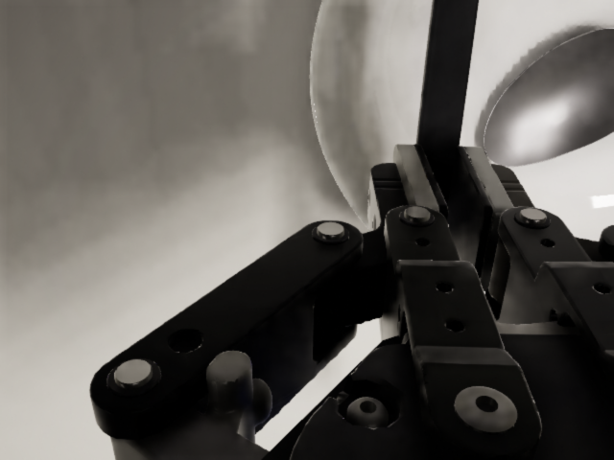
d_depth(the spot at column 23, row 339, the spot at column 277, row 254) = 179 millimetres
d_depth(the spot at column 544, row 204, the spot at column 387, row 125) = 39 millimetres
d_depth(the spot at column 534, row 156, the spot at column 350, row 404) = 152 millimetres
the spot at column 350, row 404 to the spot at column 277, row 254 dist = 37 millimetres
the spot at column 474, row 120 camera distance = 230 millimetres
Distance (the spot at column 534, row 156, the spot at column 544, row 204) = 23 millimetres
